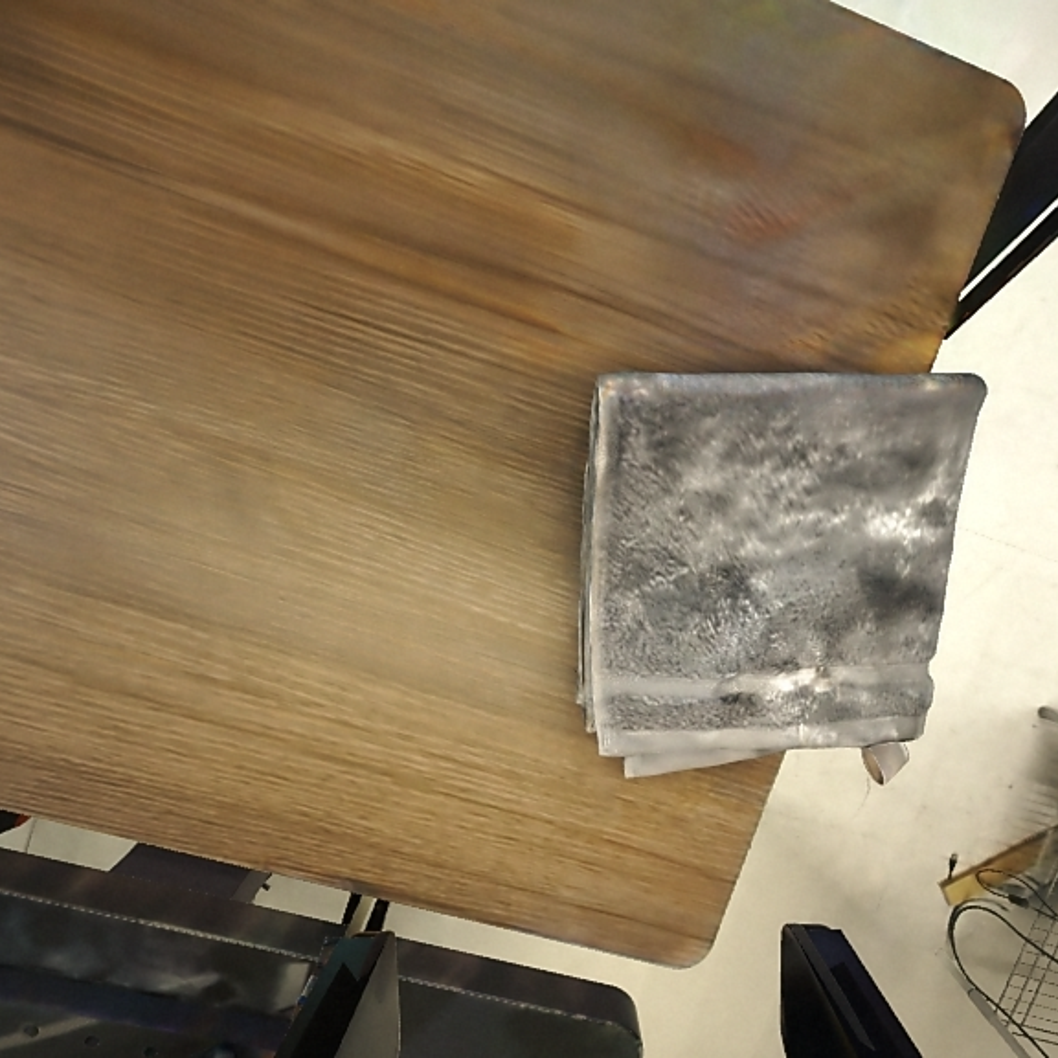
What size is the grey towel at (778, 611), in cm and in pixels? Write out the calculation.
Actual size ≈ 16.5 cm
Edges: (774, 752), (787, 372)
Size in pixels = √((787 − 774)² + (752 − 372)²) = 380 px
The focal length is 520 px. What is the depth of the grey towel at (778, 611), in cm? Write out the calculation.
Depth = focal length × actual size ÷ size in pixels = 520 × 16.5 ÷ 380 = 22.6 cm
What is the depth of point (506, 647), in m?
0.24
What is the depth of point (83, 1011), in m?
0.23
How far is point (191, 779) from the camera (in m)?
0.24
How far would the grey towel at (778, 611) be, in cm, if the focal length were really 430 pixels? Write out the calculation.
Depth = focal length × actual size ÷ size in pixels = 430 × 16.5 ÷ 380 = 18.7 cm
